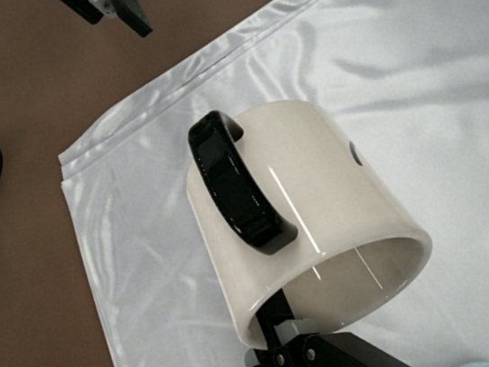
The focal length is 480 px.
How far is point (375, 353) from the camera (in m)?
0.20
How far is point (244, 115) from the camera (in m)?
0.22
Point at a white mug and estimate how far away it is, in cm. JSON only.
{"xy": [285, 196], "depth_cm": 19.3}
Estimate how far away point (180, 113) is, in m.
0.64
